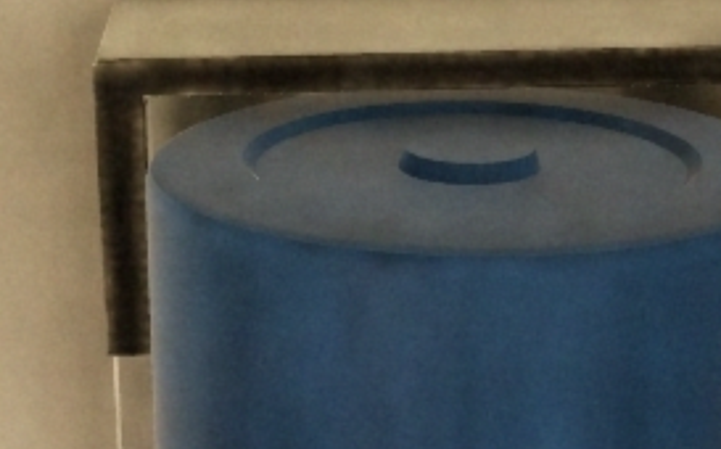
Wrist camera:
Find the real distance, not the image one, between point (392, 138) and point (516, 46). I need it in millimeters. 10
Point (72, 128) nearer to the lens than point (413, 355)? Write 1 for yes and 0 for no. 0
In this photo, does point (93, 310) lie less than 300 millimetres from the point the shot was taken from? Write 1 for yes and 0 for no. 1
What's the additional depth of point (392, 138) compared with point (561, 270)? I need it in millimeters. 20
